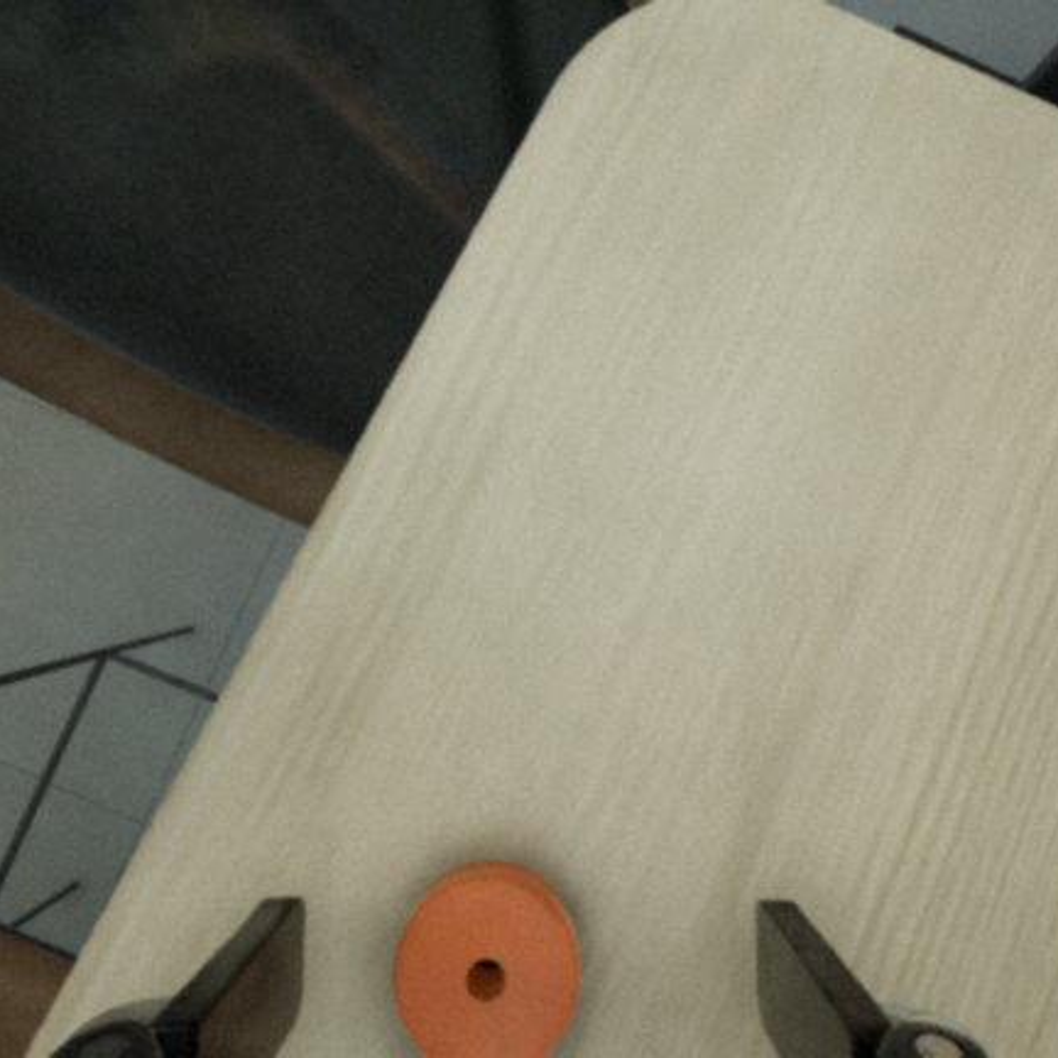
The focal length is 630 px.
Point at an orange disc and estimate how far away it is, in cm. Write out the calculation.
Pixel: (437, 983)
Edges: (394, 958), (577, 958)
Span in the image = 577 − 394 = 183 px
Real span ≈ 3.6 cm
Distance = focal length × real span / span in the image = 630 × 3.6 / 183 = 12.4 cm
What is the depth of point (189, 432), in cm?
39.7
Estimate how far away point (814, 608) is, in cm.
14.1
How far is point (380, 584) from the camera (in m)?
0.141
